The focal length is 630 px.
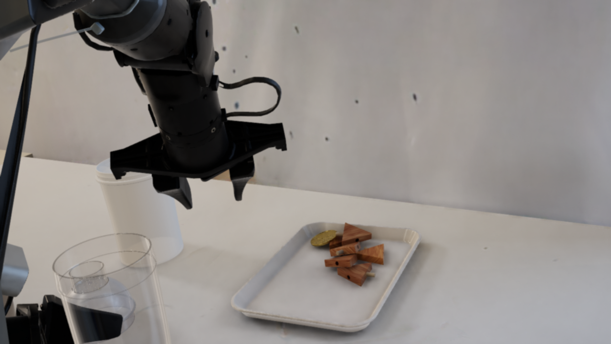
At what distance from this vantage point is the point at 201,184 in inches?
46.00

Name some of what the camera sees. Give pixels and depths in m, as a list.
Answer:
- gold coin (326, 236): 0.865 m
- clear cup (113, 280): 0.519 m
- wooden triangle block (370, 252): 0.805 m

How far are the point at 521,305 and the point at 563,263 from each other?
4.27 inches

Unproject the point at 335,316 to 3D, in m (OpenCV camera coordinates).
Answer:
(0.033, 0.159, 0.694)

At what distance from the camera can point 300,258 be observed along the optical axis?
83.5 cm

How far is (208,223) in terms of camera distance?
990mm

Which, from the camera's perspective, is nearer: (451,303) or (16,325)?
(16,325)

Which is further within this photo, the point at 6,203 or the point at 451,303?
the point at 451,303

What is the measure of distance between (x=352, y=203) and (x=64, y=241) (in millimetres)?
459

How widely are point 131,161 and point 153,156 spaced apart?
21 mm

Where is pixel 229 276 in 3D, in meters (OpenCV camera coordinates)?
(-0.098, 0.136, 0.817)

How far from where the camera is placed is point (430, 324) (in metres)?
0.663

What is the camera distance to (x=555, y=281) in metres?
0.713

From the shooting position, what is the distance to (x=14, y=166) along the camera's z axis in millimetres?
309

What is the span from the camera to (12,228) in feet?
3.522

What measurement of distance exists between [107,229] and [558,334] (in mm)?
697

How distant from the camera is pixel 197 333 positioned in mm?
701
